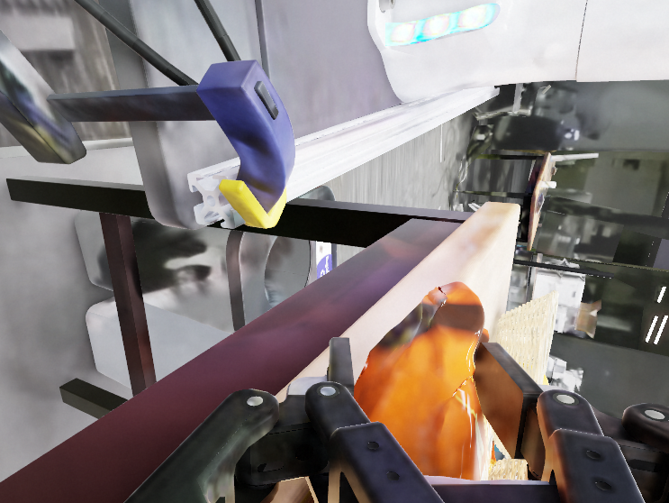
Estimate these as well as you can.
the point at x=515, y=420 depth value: 129 mm.
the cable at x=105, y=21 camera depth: 173 mm.
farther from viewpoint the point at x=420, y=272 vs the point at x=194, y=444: The point at x=420, y=272.
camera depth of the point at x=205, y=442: 93 mm.
